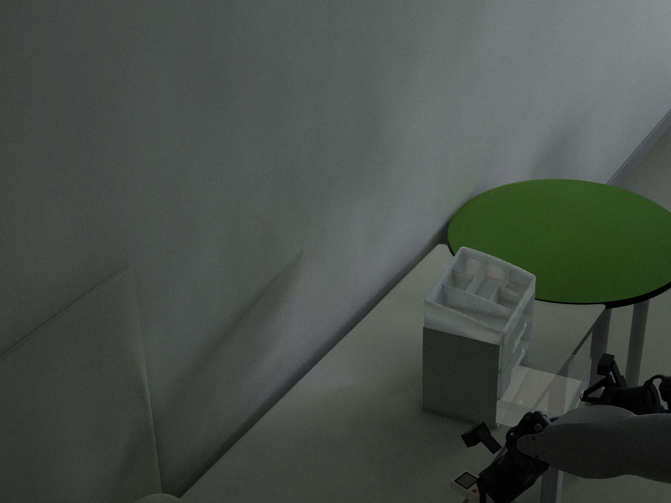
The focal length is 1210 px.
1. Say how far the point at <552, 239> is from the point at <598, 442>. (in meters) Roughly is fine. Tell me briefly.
Somewhere around 1.2 m.
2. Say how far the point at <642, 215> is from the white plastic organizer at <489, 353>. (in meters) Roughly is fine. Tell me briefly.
Somewhere around 1.0 m.
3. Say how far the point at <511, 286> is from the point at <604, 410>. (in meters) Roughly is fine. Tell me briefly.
Somewhere around 0.6 m.
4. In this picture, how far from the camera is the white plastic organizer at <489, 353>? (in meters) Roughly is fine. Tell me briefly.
Roughly 2.3 m.
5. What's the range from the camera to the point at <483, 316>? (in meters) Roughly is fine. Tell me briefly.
I'd estimate 2.4 m.
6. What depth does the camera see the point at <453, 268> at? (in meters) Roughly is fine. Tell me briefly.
2.4 m or so.
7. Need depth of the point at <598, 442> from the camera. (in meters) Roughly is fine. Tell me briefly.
1.8 m or so.
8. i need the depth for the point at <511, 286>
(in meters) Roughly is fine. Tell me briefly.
Close to 2.5 m.
